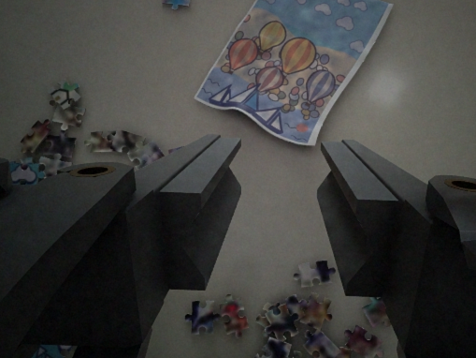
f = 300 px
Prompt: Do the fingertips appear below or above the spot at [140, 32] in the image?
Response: Below.

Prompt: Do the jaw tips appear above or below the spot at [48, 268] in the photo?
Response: Above.

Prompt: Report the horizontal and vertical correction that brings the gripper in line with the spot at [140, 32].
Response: Left: 4.1 inches; up: 2.6 inches.

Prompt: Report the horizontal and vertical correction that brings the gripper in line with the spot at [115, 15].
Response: Left: 4.9 inches; up: 3.0 inches.

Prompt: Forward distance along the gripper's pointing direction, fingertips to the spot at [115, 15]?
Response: 5.8 inches.

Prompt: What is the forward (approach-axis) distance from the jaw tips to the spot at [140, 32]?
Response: 5.6 inches.

